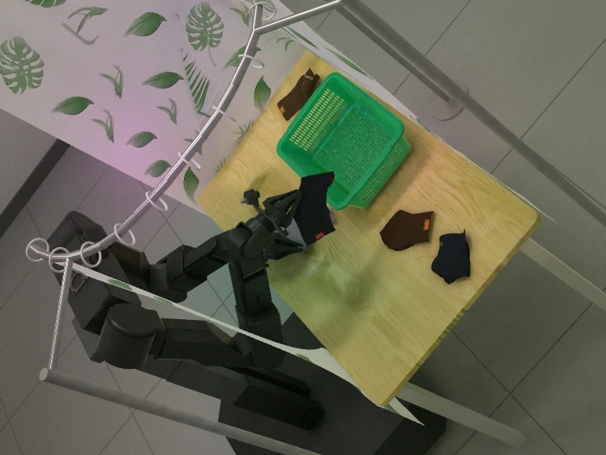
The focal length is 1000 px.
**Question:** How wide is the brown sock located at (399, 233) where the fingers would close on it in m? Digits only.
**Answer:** 0.09

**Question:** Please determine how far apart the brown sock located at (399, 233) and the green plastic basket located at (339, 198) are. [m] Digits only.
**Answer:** 0.19

